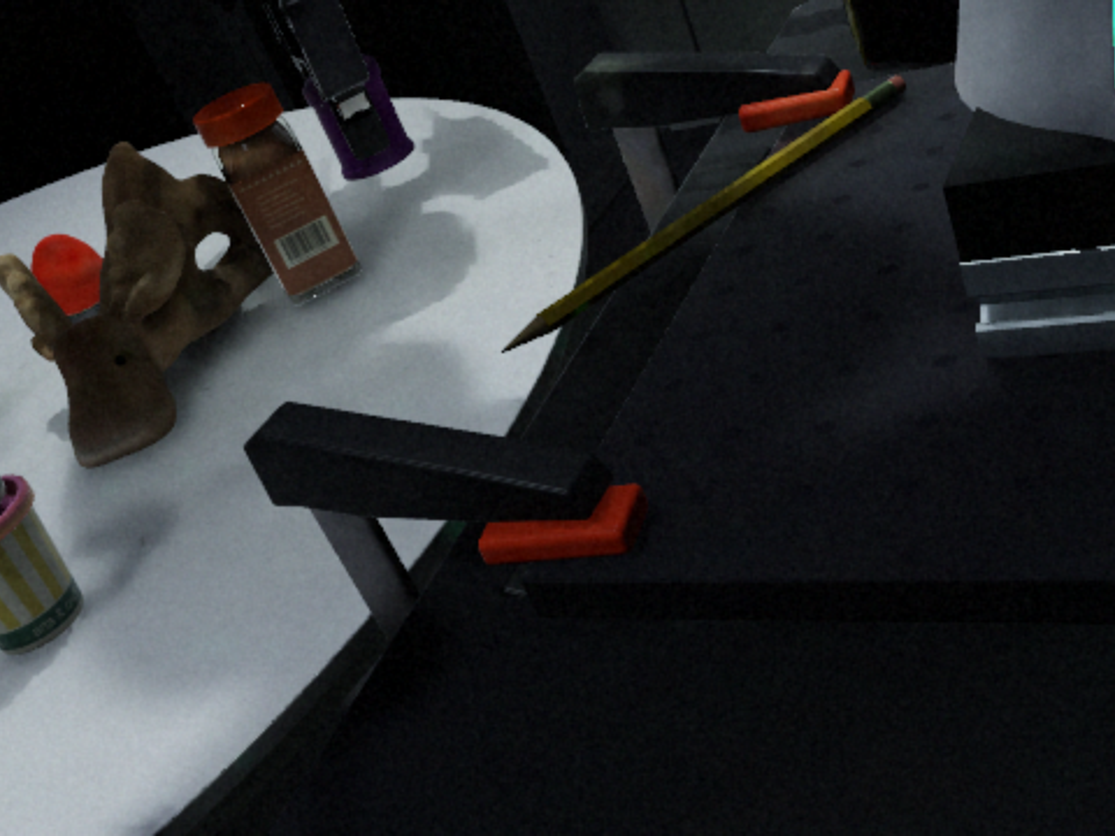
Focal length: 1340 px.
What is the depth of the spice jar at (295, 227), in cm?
69.3
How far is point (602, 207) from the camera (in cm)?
260.8
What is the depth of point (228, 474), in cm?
57.9
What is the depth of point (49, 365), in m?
0.787
